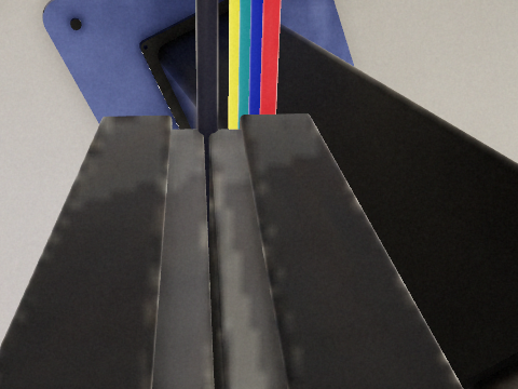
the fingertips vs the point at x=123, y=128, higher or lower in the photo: lower
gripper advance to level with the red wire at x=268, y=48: 1.5 centimeters
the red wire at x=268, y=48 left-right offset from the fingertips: 0.7 centimeters right
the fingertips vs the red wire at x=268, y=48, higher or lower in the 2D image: lower
